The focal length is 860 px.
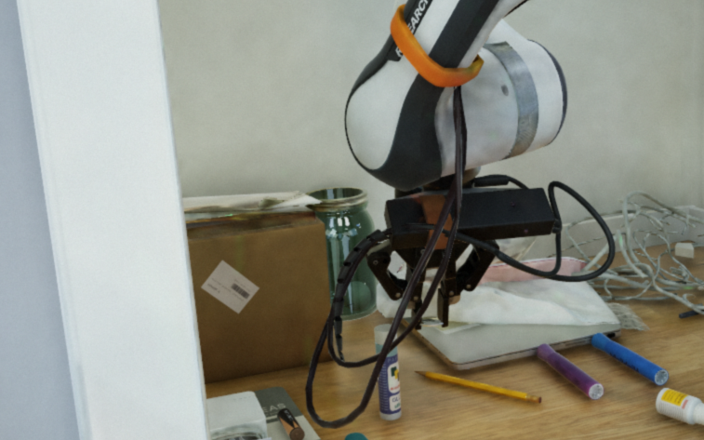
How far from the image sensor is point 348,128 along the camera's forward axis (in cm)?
66.1

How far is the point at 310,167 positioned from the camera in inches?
47.13

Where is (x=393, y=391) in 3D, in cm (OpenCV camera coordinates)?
(4.2, 16.9, 85.2)

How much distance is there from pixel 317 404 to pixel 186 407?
19.75 inches

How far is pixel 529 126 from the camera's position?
66.2cm

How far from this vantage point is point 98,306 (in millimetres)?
396

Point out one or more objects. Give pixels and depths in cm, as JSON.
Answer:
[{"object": "silver laptop", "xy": [510, 343], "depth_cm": 98.5}]

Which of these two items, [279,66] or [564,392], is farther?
[279,66]

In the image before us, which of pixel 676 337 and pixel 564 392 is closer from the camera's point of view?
pixel 564 392

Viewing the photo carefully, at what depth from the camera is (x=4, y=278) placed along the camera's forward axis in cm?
40.8

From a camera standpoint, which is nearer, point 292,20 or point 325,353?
point 325,353

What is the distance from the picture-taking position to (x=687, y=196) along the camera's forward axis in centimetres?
139.0

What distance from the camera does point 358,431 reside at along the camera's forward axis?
0.84m

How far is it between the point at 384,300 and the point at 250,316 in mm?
212

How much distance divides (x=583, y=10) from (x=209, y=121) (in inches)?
22.80

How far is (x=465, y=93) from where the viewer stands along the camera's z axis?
63.1 cm

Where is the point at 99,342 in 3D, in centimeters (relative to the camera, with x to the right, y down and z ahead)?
(-11.7, 5.7, 40.0)

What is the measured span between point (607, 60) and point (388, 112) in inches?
31.21
